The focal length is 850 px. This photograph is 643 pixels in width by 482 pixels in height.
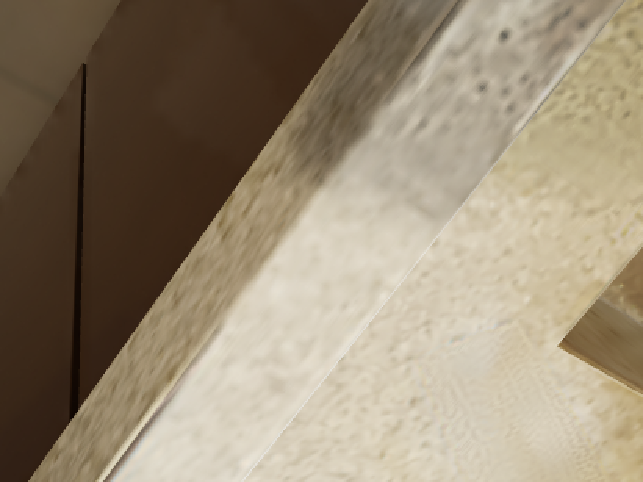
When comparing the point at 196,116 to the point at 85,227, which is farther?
the point at 85,227

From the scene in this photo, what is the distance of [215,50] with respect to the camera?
2.001 ft

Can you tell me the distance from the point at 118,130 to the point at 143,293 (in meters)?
0.31

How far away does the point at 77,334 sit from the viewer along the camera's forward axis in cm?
57.7

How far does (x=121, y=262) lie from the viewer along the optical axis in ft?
1.83

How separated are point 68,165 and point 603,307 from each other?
585 millimetres

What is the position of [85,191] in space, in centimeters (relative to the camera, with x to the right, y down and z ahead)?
(-21.2, -4.4, 75.1)

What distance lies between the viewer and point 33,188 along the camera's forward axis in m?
1.00

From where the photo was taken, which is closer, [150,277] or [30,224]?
[150,277]

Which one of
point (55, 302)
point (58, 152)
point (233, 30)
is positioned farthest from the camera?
point (58, 152)

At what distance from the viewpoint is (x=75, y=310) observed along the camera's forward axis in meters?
0.60

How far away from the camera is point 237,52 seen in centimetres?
56.2

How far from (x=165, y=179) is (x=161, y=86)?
0.527 feet

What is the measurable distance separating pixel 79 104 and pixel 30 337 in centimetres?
42.7

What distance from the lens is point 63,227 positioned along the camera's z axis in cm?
75.7

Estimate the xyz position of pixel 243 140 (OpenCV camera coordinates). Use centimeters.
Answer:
(-4.4, -5.7, 47.2)

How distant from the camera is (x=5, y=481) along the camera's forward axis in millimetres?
543

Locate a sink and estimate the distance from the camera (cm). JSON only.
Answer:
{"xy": [607, 327], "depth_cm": 46.2}
